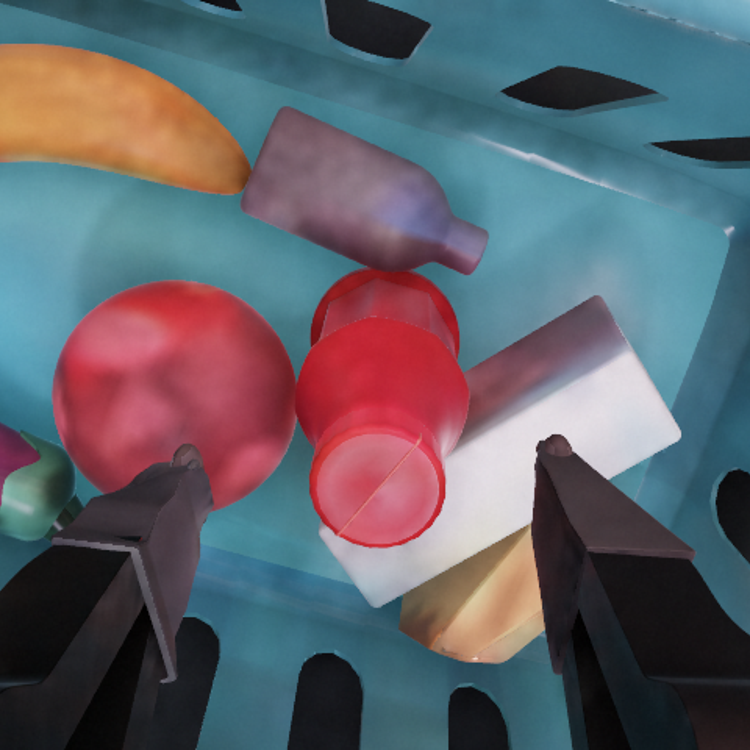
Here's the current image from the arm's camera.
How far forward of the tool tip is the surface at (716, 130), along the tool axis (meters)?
0.023 m

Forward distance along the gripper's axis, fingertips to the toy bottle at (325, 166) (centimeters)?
6.1 cm

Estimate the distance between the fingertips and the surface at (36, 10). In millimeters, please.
117 mm

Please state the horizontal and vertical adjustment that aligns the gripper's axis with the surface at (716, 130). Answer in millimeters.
50 mm to the right; 45 mm up

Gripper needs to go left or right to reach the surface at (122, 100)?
left

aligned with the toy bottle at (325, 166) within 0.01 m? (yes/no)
no

